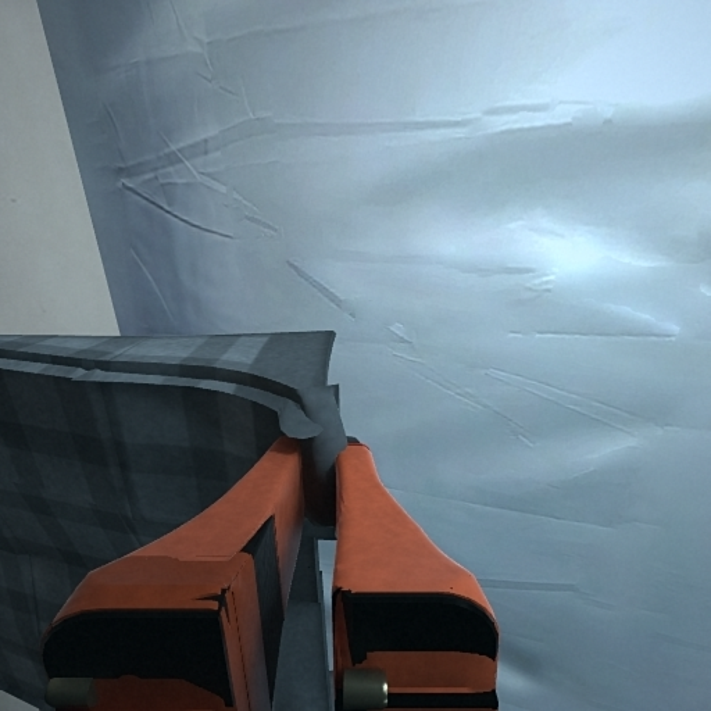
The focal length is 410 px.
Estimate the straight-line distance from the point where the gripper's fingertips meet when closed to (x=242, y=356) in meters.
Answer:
0.058

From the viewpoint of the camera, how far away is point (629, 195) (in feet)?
1.463

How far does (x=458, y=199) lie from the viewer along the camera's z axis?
49.7cm

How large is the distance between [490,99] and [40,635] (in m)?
0.588

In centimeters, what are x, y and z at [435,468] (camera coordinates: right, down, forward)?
(12.3, 17.5, 63.9)

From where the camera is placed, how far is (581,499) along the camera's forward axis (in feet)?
1.925

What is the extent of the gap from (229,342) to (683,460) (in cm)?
60.2

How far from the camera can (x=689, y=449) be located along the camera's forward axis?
51.9cm

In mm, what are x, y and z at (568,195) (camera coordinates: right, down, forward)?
(239, -179, 462)

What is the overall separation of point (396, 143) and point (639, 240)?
0.296 meters

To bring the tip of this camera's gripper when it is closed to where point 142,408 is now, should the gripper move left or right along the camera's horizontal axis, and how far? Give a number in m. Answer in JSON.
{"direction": "left", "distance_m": 0.066}

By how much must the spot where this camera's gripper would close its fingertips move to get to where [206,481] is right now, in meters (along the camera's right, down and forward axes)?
(-0.046, 0.012, 0.028)

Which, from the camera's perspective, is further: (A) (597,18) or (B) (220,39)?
(B) (220,39)

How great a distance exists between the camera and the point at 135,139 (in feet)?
1.943

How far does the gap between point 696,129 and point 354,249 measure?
1.238 feet

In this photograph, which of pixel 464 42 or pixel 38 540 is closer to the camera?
pixel 38 540

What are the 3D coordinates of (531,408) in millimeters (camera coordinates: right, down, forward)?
(238, 72, 560)

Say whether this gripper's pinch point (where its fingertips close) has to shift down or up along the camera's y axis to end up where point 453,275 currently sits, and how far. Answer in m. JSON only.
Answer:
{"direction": "up", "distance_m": 0.138}

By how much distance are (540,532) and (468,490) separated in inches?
4.75

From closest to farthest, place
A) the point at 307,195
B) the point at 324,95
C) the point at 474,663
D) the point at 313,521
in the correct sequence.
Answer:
the point at 474,663 → the point at 313,521 → the point at 324,95 → the point at 307,195

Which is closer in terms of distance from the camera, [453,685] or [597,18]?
[453,685]

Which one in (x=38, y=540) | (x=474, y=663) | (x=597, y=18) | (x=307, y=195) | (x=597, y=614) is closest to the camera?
(x=474, y=663)

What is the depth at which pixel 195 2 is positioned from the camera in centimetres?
50.6

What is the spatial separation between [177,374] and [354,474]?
0.078 metres

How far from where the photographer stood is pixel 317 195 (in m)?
0.545

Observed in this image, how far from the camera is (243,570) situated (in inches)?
2.54

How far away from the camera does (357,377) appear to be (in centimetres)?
62.2
